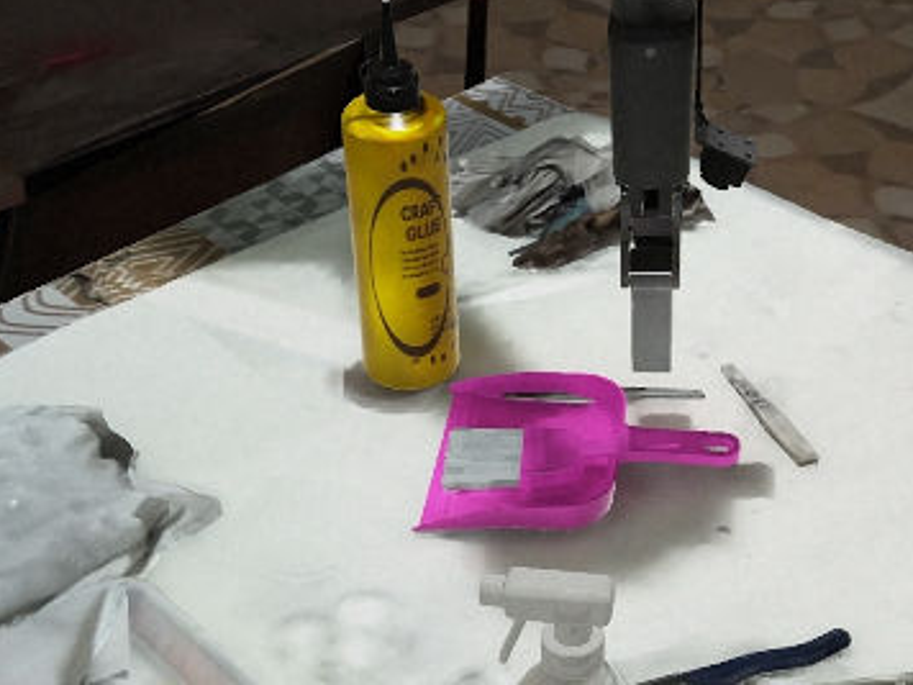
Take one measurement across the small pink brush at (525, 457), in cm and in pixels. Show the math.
Physical size ≈ 8.6 cm
Endpoints: (446, 457), (594, 457)
Size in pixels = 594 - 446 = 148 px
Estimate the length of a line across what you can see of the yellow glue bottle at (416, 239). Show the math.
Physical size ≈ 6.0 cm
Endpoints: (351, 245), (453, 237)
Size in pixels = sqrt((453 - 351)^2 + (245 - 237)^2) = 102 px
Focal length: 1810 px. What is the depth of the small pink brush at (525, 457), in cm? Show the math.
Depth = focal length * physical size / size in pixels = 1810 * 8.6 / 148 = 105.2 cm
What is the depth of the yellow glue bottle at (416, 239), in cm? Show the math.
Depth = focal length * physical size / size in pixels = 1810 * 6.0 / 102 = 106.5 cm
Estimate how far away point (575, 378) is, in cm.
109.9
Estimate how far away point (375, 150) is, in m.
1.027
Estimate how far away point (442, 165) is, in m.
1.051
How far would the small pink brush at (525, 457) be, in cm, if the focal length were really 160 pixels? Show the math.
Depth = focal length * physical size / size in pixels = 160 * 8.6 / 148 = 9.3 cm
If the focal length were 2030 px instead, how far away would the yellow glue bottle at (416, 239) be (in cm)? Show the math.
Depth = focal length * physical size / size in pixels = 2030 * 6.0 / 102 = 119.4 cm
